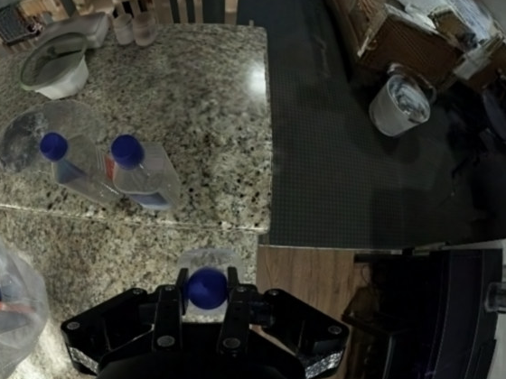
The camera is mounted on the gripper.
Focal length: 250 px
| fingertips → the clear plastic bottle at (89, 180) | 21.1 centimetres |
